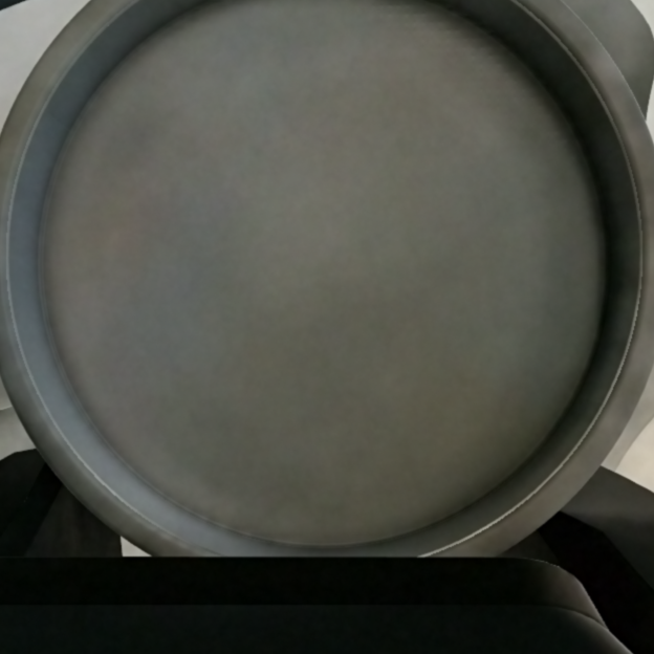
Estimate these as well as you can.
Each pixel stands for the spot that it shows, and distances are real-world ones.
For the log: distance between pixel <418, 214> and pixel <149, 388>? Round it. Approximately 3 cm
For the log: distance between pixel <581, 321> and pixel <470, 75>? Round it. Approximately 3 cm
For the log: distance between pixel <531, 263> and pixel <310, 43>? Round it. Approximately 3 cm
How far does the camera sit from pixel <420, 146>? Round it. Approximately 7 cm
If I'm looking through this camera, how far away is pixel <418, 214>? Round it. Approximately 7 cm
Say the depth of pixel <149, 388>. Round it. Approximately 7 cm
